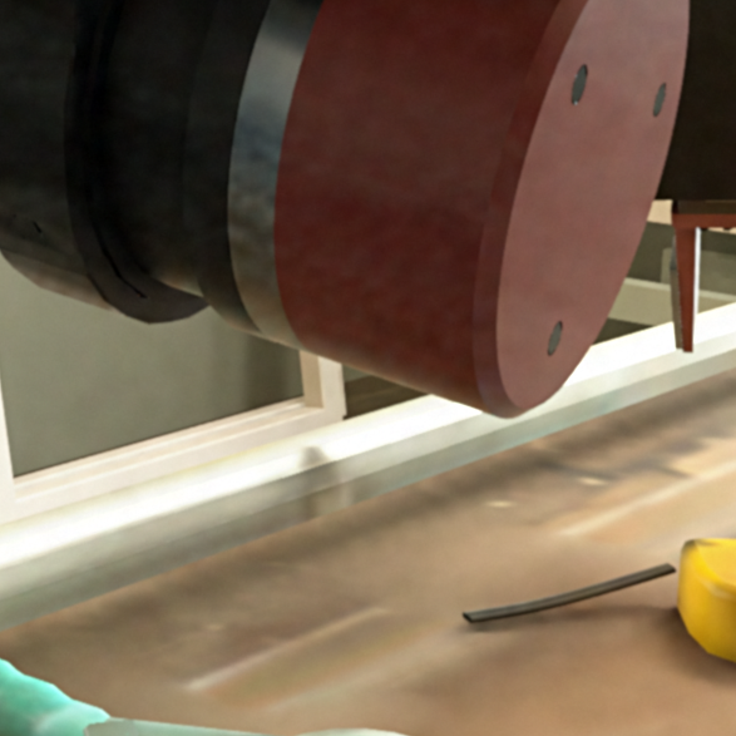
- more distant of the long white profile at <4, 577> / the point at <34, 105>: The long white profile at <4, 577>
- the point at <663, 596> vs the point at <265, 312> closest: The point at <265, 312>
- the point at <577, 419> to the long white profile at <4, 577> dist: 291mm
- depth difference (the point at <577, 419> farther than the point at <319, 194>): 519mm
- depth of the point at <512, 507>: 660mm
